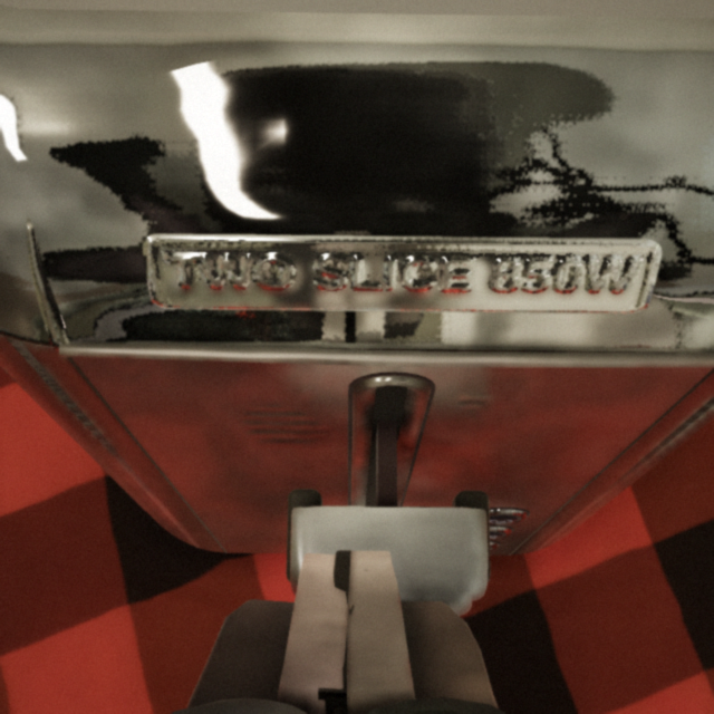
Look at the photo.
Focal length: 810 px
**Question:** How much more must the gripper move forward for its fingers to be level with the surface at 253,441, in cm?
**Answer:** 3.7 cm.

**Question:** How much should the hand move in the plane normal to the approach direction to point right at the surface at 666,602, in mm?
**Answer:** Right 96 mm, then down 53 mm.

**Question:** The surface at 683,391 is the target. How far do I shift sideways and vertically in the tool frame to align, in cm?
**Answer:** Right 4.5 cm, then up 2.7 cm.

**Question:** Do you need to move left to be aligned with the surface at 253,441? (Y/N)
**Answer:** Y.

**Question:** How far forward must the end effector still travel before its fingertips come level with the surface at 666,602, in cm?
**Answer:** 15.1 cm.

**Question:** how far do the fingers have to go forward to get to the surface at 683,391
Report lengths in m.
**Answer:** 0.016 m.

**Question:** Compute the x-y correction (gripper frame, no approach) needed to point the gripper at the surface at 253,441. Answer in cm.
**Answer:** Left 1.6 cm, then up 1.6 cm.

